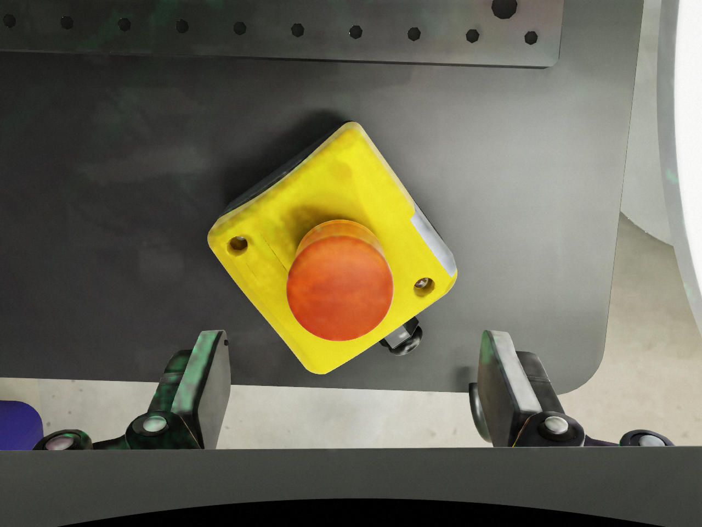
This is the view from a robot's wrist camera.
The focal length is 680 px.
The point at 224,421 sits 1.195m from the camera.
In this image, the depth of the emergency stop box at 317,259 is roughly 0.223m.
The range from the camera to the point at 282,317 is 0.274m.
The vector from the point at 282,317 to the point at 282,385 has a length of 0.082m.
